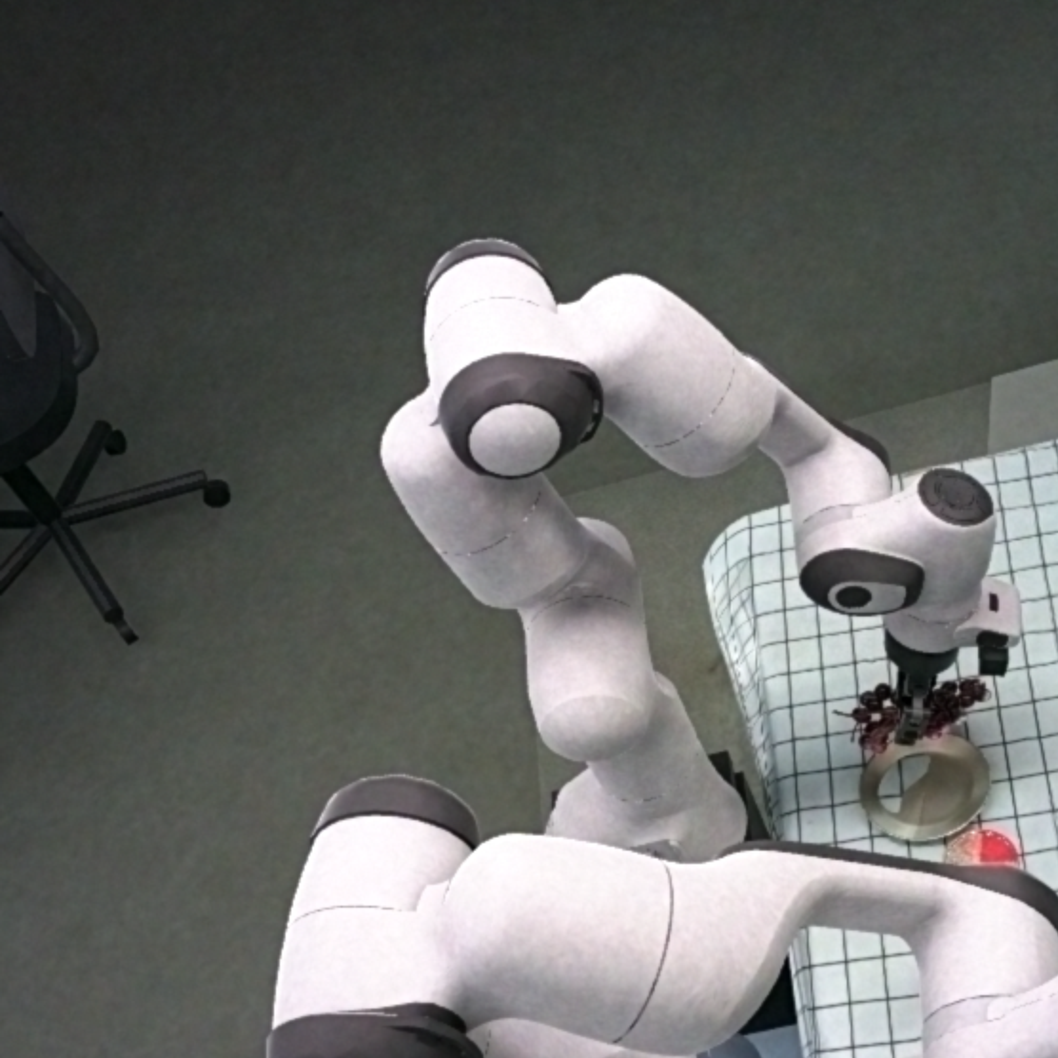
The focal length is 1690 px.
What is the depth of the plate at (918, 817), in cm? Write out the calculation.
Real size ≈ 14.0 cm
Opposite edges: (858, 797), (991, 778)
Apparent size = √((991 - 858)² + (797 - 778)²) = 134 px
Depth = focal length · real size / apparent size = 1690 · 14.0 / 134 = 176.6 cm
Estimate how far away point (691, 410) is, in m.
1.317
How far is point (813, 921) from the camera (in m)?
1.081
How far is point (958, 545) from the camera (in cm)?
148.4
